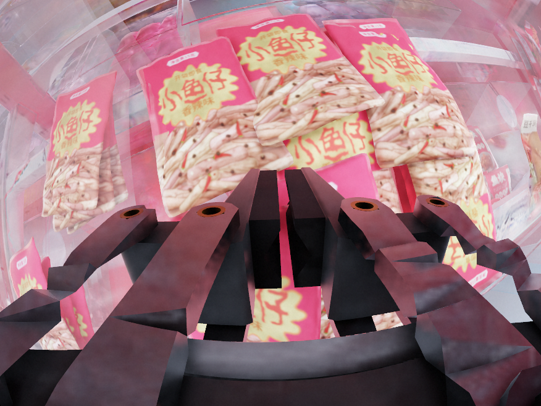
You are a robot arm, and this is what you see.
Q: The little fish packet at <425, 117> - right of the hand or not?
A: yes
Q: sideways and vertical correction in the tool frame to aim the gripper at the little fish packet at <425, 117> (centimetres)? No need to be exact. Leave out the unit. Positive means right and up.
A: 9, 4
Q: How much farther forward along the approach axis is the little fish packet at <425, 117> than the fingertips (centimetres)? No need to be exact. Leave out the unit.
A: 3
